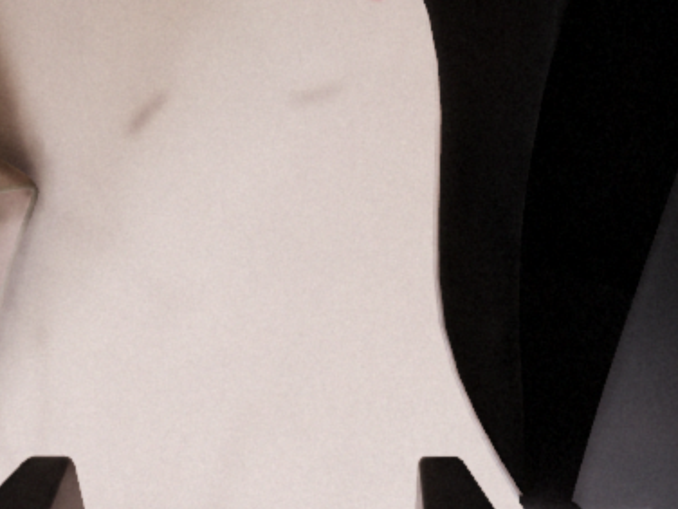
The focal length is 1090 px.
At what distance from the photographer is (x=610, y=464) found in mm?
183

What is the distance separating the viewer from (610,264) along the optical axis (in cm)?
30.0

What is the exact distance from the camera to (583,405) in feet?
0.737

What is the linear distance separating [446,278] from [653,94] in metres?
0.107

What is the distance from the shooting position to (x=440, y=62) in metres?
0.173

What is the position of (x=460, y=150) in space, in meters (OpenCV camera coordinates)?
(0.020, -0.017, 0.182)

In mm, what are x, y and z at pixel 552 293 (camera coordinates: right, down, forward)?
(57, 10, 286)

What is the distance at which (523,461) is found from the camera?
0.211 metres

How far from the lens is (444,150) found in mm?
179

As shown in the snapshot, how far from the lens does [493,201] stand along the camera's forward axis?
7.78 inches

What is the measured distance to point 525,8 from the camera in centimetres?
19.0

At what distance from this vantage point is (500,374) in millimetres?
208

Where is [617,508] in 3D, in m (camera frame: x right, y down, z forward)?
(0.050, 0.045, 0.190)
